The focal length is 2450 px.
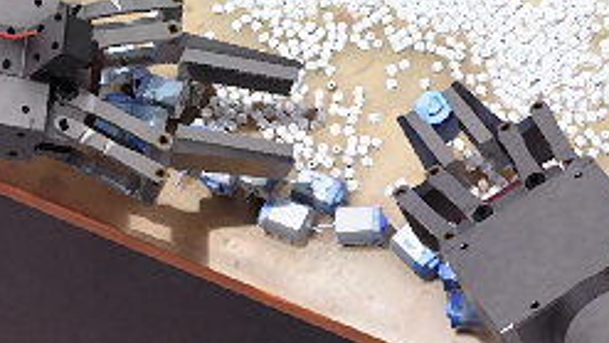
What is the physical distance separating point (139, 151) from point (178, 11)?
7.7 cm

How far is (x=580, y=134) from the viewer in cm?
129.5

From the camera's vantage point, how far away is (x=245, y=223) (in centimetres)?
130.0

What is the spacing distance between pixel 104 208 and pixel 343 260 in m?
0.135

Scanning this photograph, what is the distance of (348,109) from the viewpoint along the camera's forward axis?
131.7cm

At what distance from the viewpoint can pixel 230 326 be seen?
2087 mm

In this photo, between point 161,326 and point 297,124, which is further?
point 161,326

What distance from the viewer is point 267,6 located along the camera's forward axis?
1354 mm

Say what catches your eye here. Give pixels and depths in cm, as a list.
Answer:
- motor (430, 104): 122.9 cm

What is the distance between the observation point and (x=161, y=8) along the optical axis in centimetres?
126.2

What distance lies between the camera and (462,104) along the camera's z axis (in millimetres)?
1224

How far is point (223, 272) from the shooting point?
1.290 meters

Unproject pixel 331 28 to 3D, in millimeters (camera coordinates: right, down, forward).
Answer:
(15, -78, 1340)

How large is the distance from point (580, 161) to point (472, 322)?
15.2cm

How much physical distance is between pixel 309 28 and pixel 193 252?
0.143 meters

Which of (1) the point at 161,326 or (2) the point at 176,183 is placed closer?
(2) the point at 176,183

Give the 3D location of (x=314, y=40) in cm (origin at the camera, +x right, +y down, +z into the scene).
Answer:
(0.5, -7.1, 133.9)

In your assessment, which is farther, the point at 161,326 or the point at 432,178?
the point at 161,326
